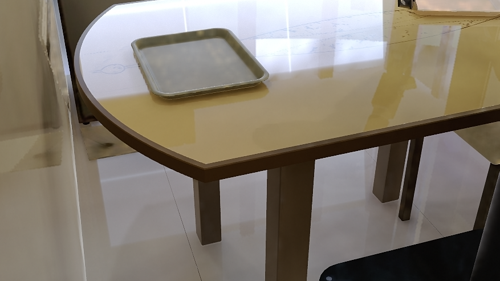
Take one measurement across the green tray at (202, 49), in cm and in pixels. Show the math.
Actual size ≈ 22.9 cm
Opposite edges: (142, 70), (251, 53)
Size in the image = sqrt((251 - 142)^2 + (70 - 53)^2) = 110 px
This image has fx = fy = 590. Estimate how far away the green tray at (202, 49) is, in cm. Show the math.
Distance = focal length * actual size / size in the image = 590 * 22.9 / 110 = 122.8 cm
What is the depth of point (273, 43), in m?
1.30
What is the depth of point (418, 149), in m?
1.82
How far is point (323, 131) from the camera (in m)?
0.97
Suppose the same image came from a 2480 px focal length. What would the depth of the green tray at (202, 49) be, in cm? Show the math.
Distance = focal length * actual size / size in the image = 2480 * 22.9 / 110 = 516.3 cm
